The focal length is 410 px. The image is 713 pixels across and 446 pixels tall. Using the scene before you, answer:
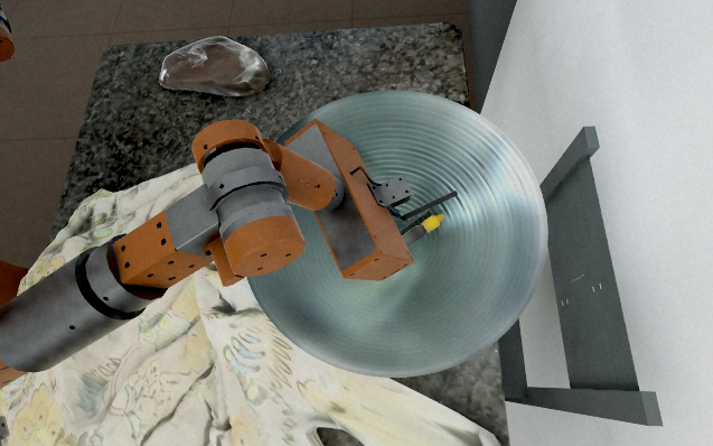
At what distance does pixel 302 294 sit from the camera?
543 mm

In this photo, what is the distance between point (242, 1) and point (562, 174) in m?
1.906

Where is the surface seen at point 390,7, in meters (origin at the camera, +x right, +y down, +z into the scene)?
(0.157, -1.012, 1.925)

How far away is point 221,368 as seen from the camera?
61.5cm

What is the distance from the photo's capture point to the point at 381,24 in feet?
6.207

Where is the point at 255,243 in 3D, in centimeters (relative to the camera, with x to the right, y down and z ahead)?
(-5.6, 1.1, 22.6)

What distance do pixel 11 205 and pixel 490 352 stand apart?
1.980 metres

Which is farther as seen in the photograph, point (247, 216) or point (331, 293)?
point (331, 293)

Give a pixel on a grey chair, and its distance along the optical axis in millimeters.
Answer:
(589, 371), 612 millimeters

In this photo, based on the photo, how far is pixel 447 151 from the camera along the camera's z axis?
1.978ft

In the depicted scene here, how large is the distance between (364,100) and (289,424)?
0.466m

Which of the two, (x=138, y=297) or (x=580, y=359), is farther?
(x=580, y=359)

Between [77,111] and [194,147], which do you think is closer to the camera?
[194,147]

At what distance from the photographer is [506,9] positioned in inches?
49.22

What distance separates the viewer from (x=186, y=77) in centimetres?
84.7

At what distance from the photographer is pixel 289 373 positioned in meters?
0.573

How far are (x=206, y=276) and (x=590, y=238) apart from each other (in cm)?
55.7

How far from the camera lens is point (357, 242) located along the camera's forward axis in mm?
366
